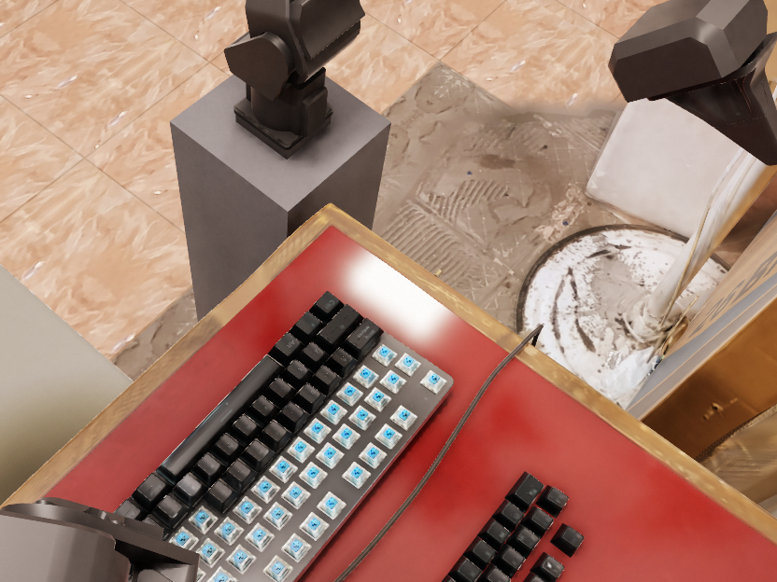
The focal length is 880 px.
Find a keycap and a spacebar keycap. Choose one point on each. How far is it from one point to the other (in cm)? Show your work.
Keycap: pixel (147, 498), depth ≈ 58.7 cm
Spacebar keycap: pixel (235, 401), depth ≈ 62.7 cm
Gap across the image ≈ 8.2 cm
Depth gap = 62.7 - 58.7 = 4.0 cm
Total distance = √(gap across the image² + depth gap²) = √(8.2² + 4.0²) = 9.1 cm
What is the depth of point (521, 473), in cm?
65.7
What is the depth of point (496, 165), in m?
1.855
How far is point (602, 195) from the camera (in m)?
1.815
